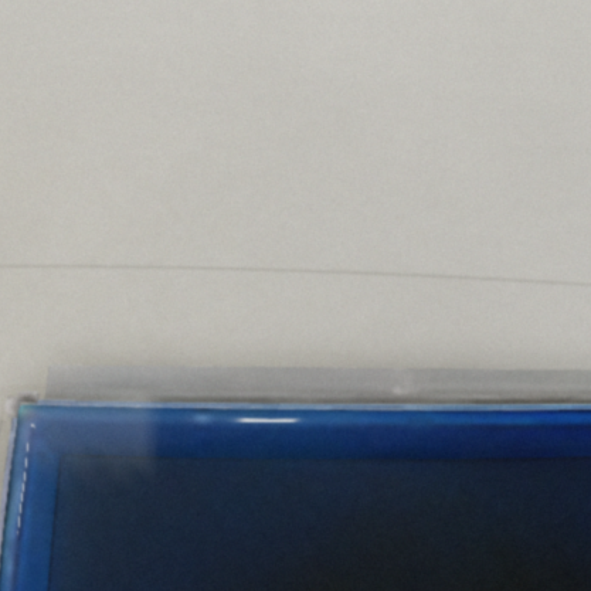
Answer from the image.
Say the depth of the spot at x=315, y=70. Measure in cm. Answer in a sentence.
The camera sees the spot at x=315, y=70 at a depth of 18.0 centimeters.
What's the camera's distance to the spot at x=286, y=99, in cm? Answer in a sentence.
The range from the camera to the spot at x=286, y=99 is 17.5 centimeters.
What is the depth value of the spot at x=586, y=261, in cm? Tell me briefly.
The depth of the spot at x=586, y=261 is 15.4 centimeters.
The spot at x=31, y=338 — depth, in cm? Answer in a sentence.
The spot at x=31, y=338 appears at a camera distance of 14.1 centimeters.
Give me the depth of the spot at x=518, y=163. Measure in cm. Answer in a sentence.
Seen from the camera, the spot at x=518, y=163 lies at a depth of 16.7 centimeters.
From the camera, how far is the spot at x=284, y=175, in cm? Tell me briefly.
The camera depth at the spot at x=284, y=175 is 16.3 centimeters.
